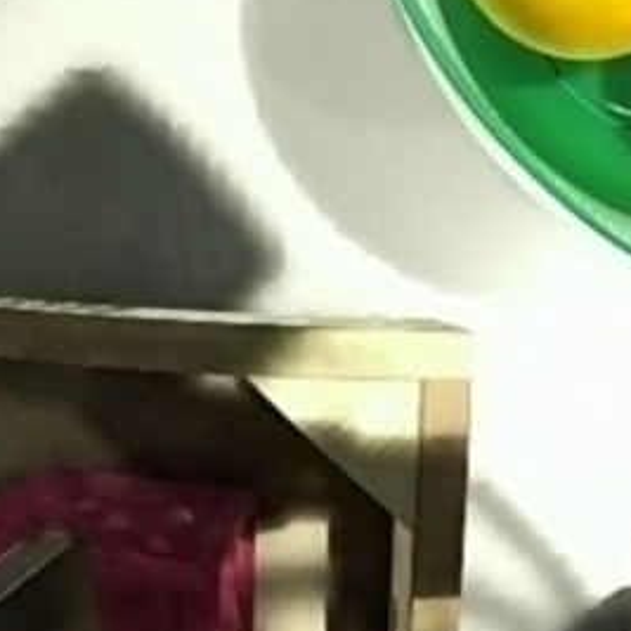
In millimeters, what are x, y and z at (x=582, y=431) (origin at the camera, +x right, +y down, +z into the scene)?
(66, 30, 168)

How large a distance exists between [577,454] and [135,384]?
0.11 meters

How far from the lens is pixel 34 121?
0.17m

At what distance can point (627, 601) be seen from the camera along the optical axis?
168 mm

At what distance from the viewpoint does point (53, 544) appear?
3.02 inches

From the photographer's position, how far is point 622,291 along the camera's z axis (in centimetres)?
16.7

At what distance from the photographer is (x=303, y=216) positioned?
170 mm

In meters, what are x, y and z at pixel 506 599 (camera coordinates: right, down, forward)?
(0.048, 0.075, 0.170)

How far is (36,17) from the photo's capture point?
0.566 ft

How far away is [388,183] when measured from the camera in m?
0.17

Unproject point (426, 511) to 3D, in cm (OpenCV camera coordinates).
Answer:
(1.8, 3.4, 11.8)

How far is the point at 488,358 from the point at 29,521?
11.1 cm

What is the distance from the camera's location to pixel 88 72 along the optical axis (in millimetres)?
172

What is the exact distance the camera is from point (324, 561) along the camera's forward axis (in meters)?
0.17

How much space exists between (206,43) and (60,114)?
43 mm

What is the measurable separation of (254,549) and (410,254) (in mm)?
81
